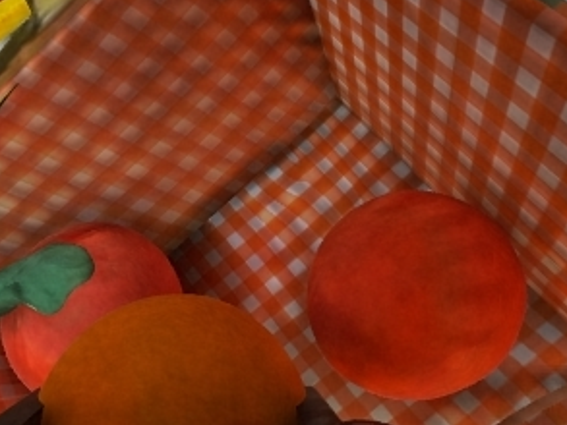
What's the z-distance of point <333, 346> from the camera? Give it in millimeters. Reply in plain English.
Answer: The distance between the lens and point <333, 346> is 152 mm.
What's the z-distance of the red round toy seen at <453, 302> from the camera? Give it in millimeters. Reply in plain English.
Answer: The distance between the lens and the red round toy seen at <453, 302> is 139 mm.
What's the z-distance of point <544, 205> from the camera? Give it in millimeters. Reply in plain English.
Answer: The distance between the lens and point <544, 205> is 139 mm.
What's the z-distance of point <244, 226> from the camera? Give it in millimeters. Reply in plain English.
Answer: The distance between the lens and point <244, 226> is 213 mm.
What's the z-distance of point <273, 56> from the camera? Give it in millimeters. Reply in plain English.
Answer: The distance between the lens and point <273, 56> is 184 mm.
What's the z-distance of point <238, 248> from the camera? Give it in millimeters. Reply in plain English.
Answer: The distance between the lens and point <238, 248> is 212 mm.
